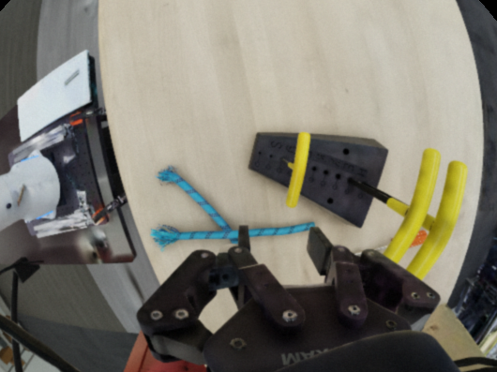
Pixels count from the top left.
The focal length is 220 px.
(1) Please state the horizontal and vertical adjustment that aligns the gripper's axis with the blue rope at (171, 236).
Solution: Along its own axes, the gripper should go toward the blue rope at (171, 236) by 145 millimetres to the left and 78 millimetres down.
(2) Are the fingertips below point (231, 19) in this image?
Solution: Yes.
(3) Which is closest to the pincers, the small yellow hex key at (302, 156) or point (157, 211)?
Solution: Among the small yellow hex key at (302, 156) and point (157, 211), the end effector's fingertips are closer to the small yellow hex key at (302, 156).
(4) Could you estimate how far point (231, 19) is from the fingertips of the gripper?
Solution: The separation between the fingertips and point (231, 19) measures 324 millimetres.
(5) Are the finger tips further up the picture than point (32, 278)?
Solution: Yes.
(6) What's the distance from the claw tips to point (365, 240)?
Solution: Distance from the claw tips to point (365, 240) is estimated at 289 millimetres.
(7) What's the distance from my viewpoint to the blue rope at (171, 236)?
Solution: The blue rope at (171, 236) has a depth from the camera of 345 millimetres.
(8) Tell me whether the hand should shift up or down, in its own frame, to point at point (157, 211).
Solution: For pointing at point (157, 211), the required vertical shift in gripper coordinates is down.
